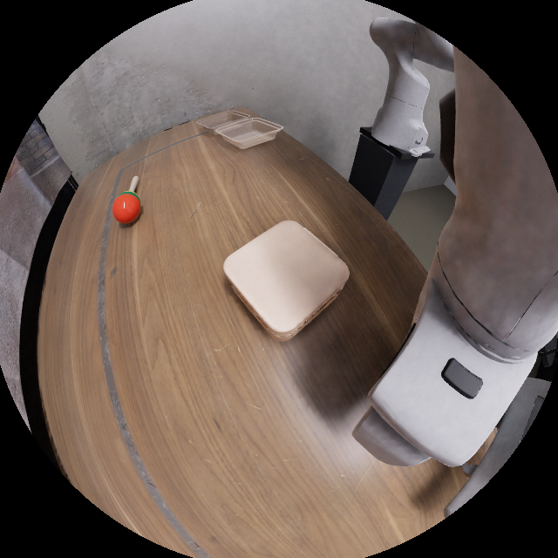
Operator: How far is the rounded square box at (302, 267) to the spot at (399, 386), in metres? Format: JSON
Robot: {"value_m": 0.139}
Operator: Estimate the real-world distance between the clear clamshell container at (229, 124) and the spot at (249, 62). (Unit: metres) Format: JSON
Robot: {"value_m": 0.395}
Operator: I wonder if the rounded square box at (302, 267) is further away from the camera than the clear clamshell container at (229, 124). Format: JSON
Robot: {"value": false}
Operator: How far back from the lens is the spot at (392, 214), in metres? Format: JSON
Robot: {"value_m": 1.483}
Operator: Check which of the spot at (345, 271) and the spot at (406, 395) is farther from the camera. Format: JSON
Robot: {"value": "spot at (345, 271)"}
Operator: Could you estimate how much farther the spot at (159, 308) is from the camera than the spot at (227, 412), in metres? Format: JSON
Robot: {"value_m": 0.053}
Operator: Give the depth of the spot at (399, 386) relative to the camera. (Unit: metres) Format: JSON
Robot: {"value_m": 0.064}
